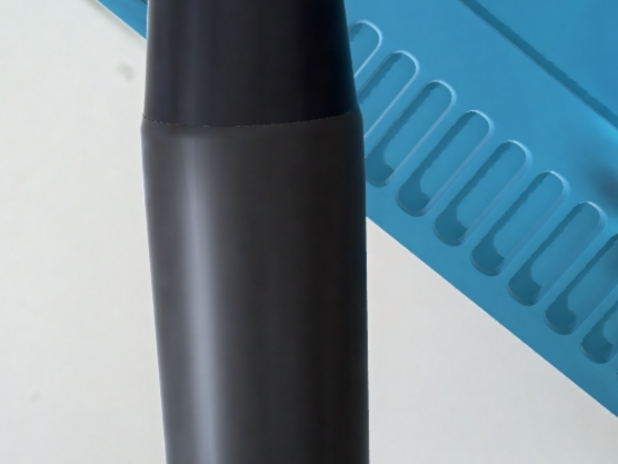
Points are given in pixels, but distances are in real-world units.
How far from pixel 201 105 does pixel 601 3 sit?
8.2 centimetres

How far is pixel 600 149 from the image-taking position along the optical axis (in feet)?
0.46

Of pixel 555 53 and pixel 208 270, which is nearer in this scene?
pixel 208 270

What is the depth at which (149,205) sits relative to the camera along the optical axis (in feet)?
0.27

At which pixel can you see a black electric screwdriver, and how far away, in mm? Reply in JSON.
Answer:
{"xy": [232, 349], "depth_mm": 79}

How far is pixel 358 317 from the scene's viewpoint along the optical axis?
83 millimetres

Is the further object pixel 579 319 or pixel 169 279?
pixel 579 319

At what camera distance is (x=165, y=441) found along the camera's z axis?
3.44 inches

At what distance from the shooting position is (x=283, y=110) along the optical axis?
7.5cm

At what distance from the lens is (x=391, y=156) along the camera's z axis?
0.477 feet

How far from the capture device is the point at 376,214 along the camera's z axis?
0.475ft

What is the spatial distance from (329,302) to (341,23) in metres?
0.02

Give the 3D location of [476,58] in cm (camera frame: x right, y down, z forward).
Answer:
(2.3, -2.3, 14.0)

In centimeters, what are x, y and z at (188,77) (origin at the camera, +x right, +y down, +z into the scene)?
(-0.9, -1.1, 7.5)

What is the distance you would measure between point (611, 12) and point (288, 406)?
0.08 metres

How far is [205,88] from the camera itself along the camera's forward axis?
7.5 cm
